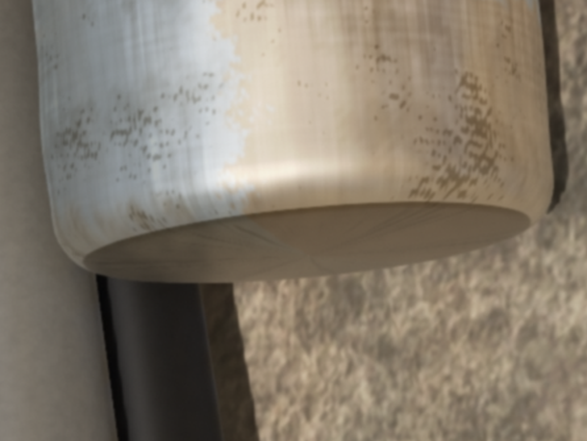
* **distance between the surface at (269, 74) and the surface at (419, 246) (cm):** 15.4
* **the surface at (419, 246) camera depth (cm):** 79.0
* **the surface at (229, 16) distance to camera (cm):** 68.0
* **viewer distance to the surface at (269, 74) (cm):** 67.4
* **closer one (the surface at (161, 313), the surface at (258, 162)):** surface at (258, 162)
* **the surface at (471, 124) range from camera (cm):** 69.5
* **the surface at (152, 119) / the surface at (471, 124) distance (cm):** 13.4
